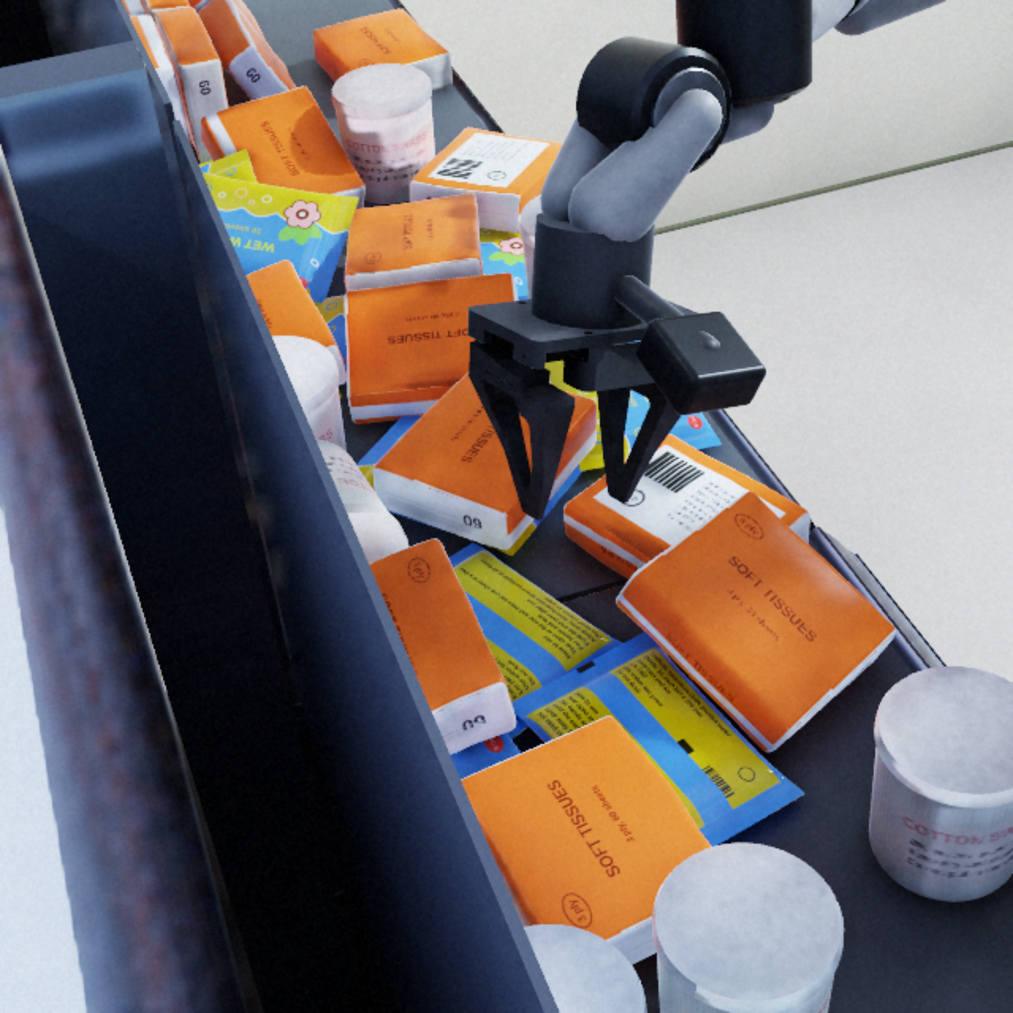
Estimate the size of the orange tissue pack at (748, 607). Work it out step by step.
Physical size ≈ 10.9 cm
Edges: (680, 539), (835, 695)
Size in pixels = √((835 - 680)² + (695 - 539)²) = 220 px
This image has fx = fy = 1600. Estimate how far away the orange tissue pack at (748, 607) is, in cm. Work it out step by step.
Distance = focal length · physical size / size in pixels = 1600 · 10.9 / 220 = 79.3 cm
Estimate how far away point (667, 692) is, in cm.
81.3
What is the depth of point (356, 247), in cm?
108.7
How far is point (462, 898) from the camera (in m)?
0.410
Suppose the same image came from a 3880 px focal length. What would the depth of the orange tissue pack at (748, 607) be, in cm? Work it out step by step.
Distance = focal length · physical size / size in pixels = 3880 · 10.9 / 220 = 192.2 cm
